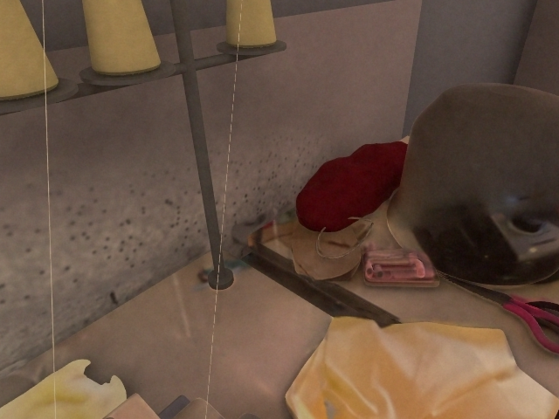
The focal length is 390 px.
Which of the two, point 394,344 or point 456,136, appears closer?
point 394,344

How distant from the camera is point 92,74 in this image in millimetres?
378

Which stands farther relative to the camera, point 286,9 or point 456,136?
point 286,9

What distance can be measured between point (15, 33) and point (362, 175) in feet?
1.799

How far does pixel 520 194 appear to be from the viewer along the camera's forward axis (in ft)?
1.669

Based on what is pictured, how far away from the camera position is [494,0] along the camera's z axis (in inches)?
54.11

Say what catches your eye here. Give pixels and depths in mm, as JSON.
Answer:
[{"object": "pink handled scissors", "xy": [507, 300], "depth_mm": 559}, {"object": "large rounded dome", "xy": [461, 165], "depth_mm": 527}, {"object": "thread cone", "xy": [113, 39], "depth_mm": 354}]

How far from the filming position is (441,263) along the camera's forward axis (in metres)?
0.597

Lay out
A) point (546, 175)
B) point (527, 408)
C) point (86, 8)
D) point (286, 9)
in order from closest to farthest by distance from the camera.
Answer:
point (86, 8)
point (527, 408)
point (546, 175)
point (286, 9)

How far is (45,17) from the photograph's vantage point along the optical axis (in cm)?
41.5

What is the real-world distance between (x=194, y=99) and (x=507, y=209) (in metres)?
0.443

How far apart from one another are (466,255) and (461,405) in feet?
0.773

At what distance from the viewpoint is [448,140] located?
539 mm

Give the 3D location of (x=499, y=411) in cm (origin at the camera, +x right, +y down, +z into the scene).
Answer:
(24.0, 22.1, 41.0)

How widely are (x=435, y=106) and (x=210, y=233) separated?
0.393m

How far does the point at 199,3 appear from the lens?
535 millimetres

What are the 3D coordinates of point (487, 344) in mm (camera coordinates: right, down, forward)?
(272, 176, 489)

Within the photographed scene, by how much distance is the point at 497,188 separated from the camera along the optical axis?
0.513m
